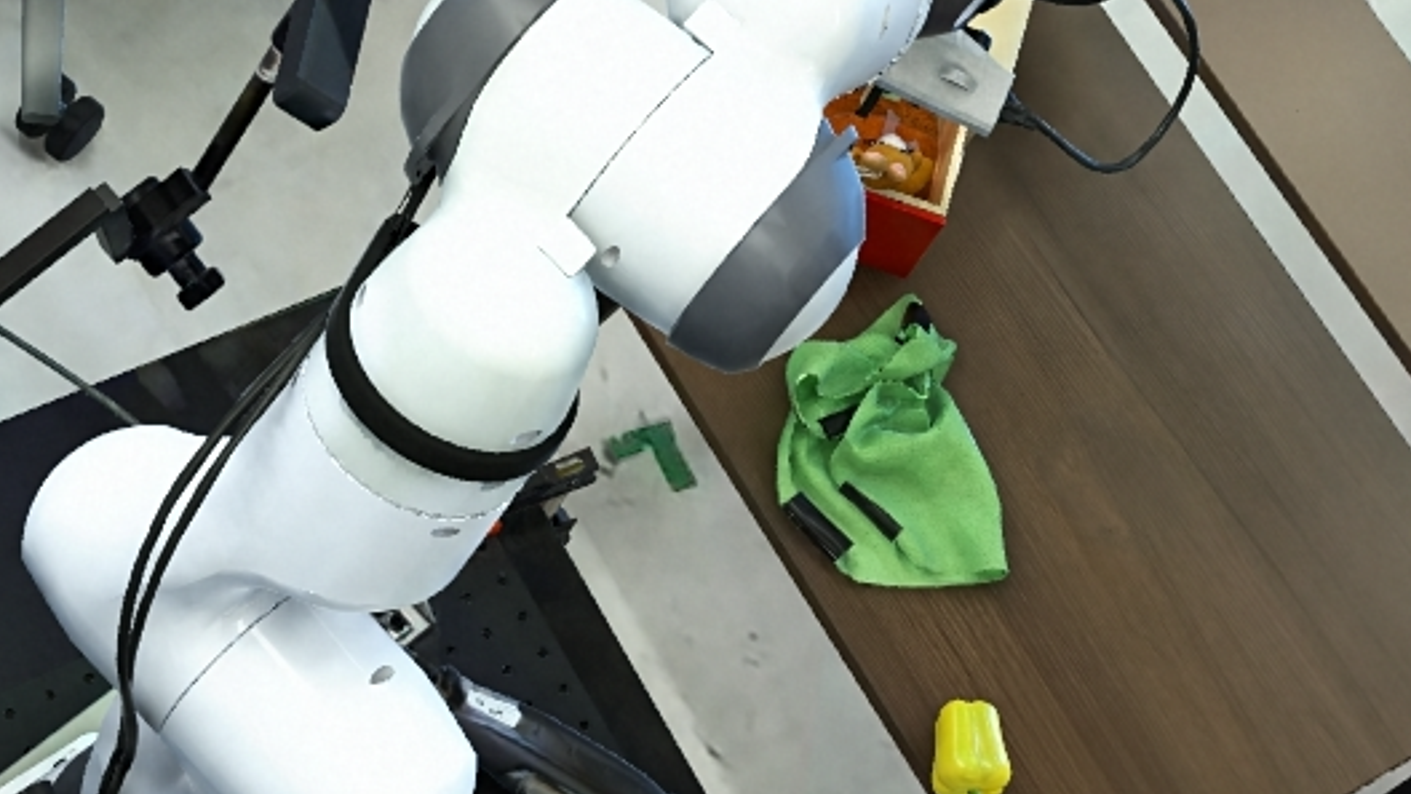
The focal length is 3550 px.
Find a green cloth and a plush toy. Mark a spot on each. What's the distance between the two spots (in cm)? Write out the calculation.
Green cloth: at (864, 402), depth ≈ 230.0 cm
Plush toy: at (912, 172), depth ≈ 232.8 cm
Gap in the image plane ≈ 15.2 cm
Depth gap = 232.8 - 230.0 = 2.8 cm
Straight-line distance = √(gap in the image plane² + depth gap²) = √(15.2² + 2.8²) = 15.5 cm
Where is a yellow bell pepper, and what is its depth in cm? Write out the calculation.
Pixel: (958, 744)
Opposite edges: (935, 756), (1007, 756)
Apparent size = 1007 - 935 = 72 px
True size ≈ 4.4 cm
Depth = focal length · true size / apparent size = 3550 · 4.4 / 72 = 216.9 cm
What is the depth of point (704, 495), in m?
3.070
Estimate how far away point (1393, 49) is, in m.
2.454
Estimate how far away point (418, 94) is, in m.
1.513
